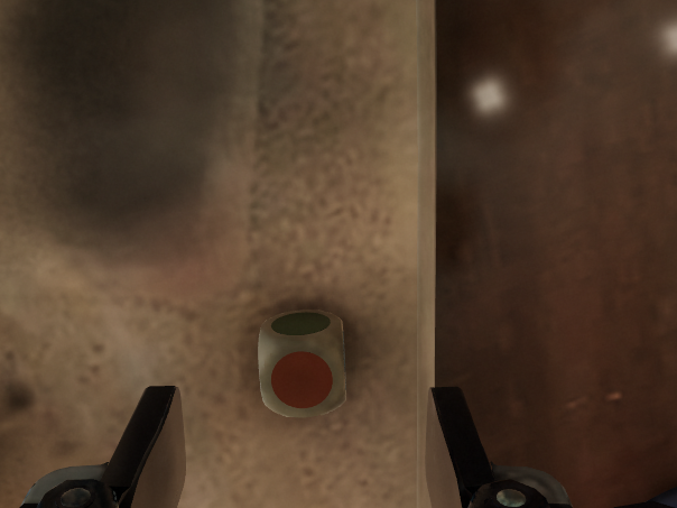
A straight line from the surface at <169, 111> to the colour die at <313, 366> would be 0.071m long.
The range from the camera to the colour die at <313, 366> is 0.193m.
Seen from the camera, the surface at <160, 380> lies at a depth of 0.218m.
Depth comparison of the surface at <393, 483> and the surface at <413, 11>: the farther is the surface at <393, 483>.
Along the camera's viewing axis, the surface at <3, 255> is 0.208m out.
